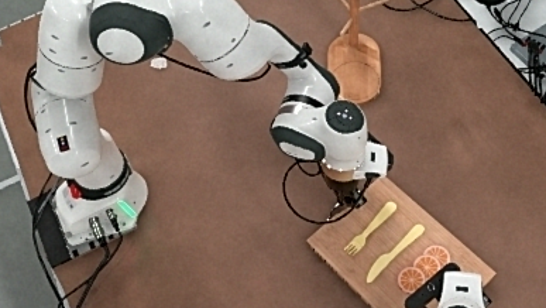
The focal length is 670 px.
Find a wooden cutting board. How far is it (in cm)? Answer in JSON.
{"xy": [385, 291], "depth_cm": 137.9}
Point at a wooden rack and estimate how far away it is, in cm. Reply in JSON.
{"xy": [343, 57], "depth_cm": 170.2}
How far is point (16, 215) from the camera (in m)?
2.426
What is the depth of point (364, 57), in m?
1.697
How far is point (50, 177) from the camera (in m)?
1.573
